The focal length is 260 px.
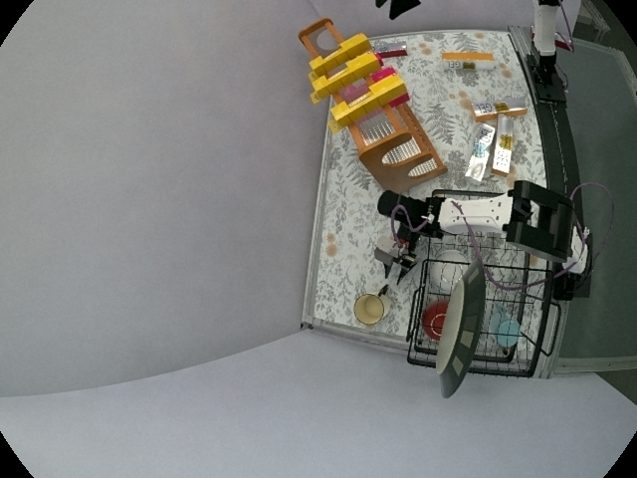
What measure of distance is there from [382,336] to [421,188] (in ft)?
1.48

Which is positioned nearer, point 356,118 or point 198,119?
point 198,119

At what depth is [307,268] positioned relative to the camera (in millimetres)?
846

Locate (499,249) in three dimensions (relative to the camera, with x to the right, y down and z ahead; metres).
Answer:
(0.487, 0.028, 0.572)

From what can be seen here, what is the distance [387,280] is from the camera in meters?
0.71

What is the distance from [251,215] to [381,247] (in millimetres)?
307

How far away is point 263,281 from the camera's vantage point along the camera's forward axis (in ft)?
2.13

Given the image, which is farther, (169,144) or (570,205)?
(169,144)

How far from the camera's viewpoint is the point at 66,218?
9.15 inches

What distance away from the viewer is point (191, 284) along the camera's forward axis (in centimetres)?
45.1

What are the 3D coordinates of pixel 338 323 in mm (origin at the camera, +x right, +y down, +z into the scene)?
(64, 265, 776)

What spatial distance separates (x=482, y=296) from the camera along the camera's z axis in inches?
9.87

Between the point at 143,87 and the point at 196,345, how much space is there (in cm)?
50.0

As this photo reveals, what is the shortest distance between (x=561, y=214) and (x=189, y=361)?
0.71 metres

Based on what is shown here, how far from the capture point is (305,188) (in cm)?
79.4

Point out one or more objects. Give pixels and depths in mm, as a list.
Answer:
- large plate (468, 297): 284 mm
- yellow toothpaste box (380, 94): 430 mm
- black wire dish rack (476, 358): 525 mm
- cream mug (368, 311): 720 mm
- brown wooden shelf (381, 147): 454 mm

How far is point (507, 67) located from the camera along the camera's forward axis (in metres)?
0.57

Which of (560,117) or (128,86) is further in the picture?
(560,117)
